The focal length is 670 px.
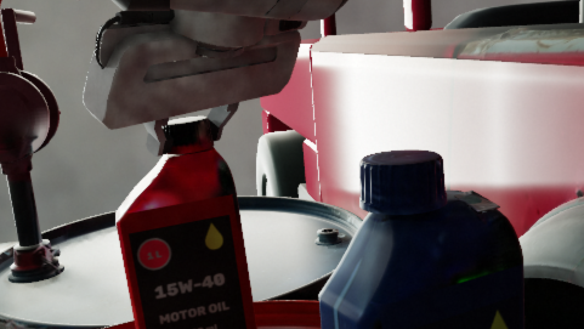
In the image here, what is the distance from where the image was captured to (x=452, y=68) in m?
1.00

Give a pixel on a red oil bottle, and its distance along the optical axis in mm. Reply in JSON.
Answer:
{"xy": [198, 288], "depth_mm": 604}

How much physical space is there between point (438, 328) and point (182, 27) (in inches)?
11.52

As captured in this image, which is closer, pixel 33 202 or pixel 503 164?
pixel 503 164

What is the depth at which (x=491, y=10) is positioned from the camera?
1534mm

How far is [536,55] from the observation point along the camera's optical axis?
2.526 ft

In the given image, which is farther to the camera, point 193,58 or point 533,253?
point 533,253

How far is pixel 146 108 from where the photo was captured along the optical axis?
526 millimetres

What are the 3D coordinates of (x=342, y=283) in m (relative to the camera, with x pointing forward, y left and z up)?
(0.374, -0.028, -0.066)

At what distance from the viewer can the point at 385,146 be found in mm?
1361

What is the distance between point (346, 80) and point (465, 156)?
2.230 ft

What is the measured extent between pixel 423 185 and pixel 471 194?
4.9cm

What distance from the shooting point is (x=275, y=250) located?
999mm

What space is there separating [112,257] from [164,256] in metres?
0.47

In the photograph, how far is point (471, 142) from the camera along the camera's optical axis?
3.135 ft

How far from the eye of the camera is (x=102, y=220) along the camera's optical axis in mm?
1212

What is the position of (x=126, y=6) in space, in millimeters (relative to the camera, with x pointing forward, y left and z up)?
(387, 95, 91)

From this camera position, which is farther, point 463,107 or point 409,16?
point 409,16
